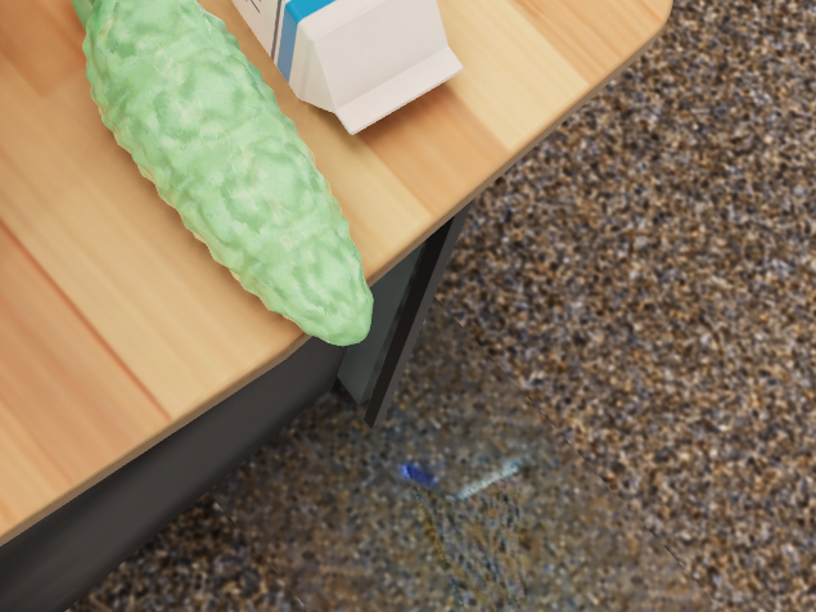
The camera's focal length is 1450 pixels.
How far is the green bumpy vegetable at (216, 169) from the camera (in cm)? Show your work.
Real size ≈ 3.6 cm
Endpoints: (169, 204), (287, 118)
Size in the image = sqrt((287 - 169)^2 + (204 - 118)^2) = 146 px
Distance from the camera = focal length * real size / size in the image = 1450 * 3.6 / 146 = 35.8 cm
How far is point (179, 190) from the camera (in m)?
0.353
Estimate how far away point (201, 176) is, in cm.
34.7
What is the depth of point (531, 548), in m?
0.898
